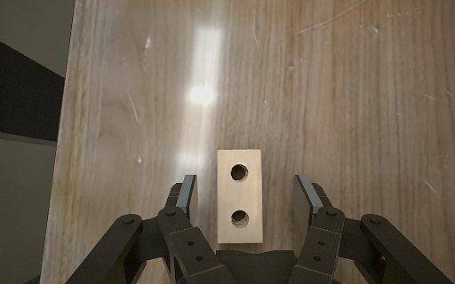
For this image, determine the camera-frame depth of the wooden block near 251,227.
Measured from the camera, the wooden block near 251,227 is 20 centimetres away.
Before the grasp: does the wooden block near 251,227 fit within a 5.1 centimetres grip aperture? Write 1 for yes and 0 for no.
1
